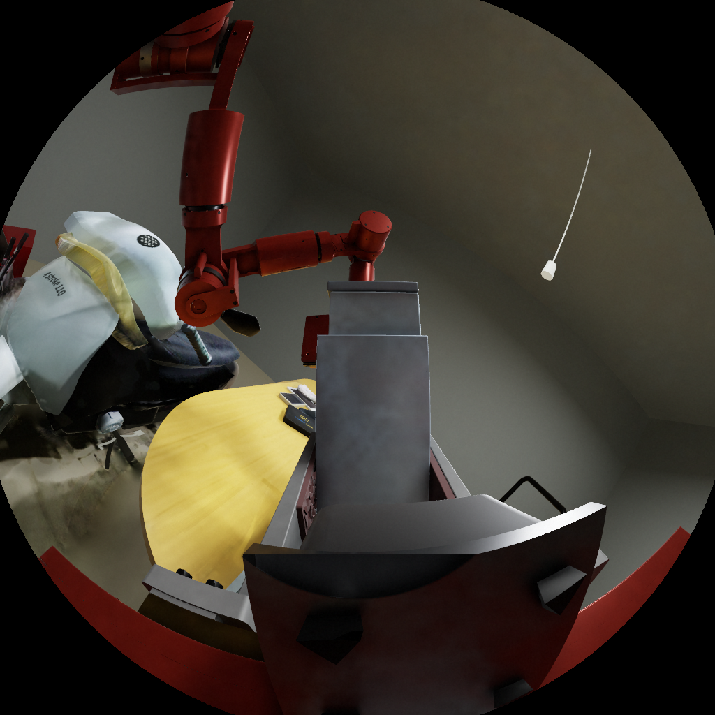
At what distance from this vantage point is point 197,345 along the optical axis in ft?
1.90

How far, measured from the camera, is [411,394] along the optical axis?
4.00 inches

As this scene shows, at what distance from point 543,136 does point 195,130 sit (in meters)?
1.86

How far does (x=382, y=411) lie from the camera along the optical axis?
0.10 meters

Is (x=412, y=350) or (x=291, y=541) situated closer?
(x=291, y=541)

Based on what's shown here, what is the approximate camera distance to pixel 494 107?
0.92 metres

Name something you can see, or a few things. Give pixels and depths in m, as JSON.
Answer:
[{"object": "black box", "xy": [304, 422], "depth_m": 0.709}]

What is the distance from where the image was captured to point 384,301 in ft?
0.37

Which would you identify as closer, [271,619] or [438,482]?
[271,619]

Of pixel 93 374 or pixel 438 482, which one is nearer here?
pixel 438 482

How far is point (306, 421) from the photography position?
724 mm

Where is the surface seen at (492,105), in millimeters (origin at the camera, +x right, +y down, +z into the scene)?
(838, -1566, 906)

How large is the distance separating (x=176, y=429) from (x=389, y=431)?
405 mm

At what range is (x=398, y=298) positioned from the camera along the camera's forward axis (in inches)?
4.42

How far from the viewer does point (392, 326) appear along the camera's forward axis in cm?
11.0

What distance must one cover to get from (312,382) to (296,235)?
0.96 metres

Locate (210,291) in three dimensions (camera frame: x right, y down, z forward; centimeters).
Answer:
(-16.6, -7.4, 25.5)

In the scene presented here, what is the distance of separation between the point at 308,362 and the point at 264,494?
22.9cm
